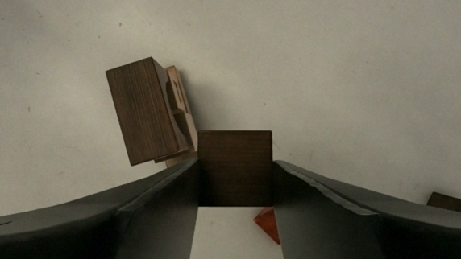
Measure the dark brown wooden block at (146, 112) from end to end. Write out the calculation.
Physical size ≈ 5.9 cm
Edge pixels: (131, 62), (160, 157)
Apparent size = √((160 - 131)² + (157 - 62)²) = 99 px
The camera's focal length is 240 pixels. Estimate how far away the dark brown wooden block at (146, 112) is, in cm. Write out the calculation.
Distance = focal length · physical size / apparent size = 240 · 5.9 / 99 = 14.3 cm
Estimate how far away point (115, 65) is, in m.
0.225
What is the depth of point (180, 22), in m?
0.228
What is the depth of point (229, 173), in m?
0.095
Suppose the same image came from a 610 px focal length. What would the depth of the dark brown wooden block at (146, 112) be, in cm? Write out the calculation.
Distance = focal length · physical size / apparent size = 610 · 5.9 / 99 = 36.4 cm
